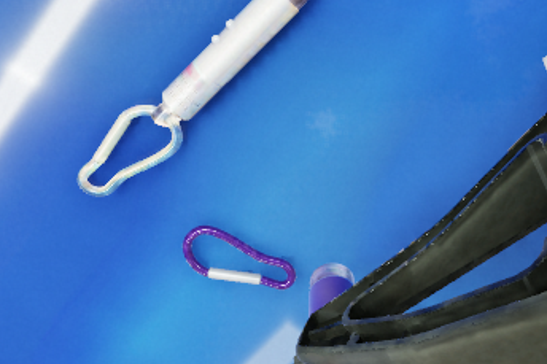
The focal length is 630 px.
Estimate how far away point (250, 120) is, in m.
0.230
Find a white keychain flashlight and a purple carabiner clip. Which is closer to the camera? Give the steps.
White keychain flashlight: pixel (256, 34), depth ≈ 20.5 cm
Purple carabiner clip: pixel (267, 280), depth ≈ 25.7 cm
Depths: 20.5 < 25.7
Closer to the camera: white keychain flashlight
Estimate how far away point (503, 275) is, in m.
0.262
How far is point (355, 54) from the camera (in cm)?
22.1
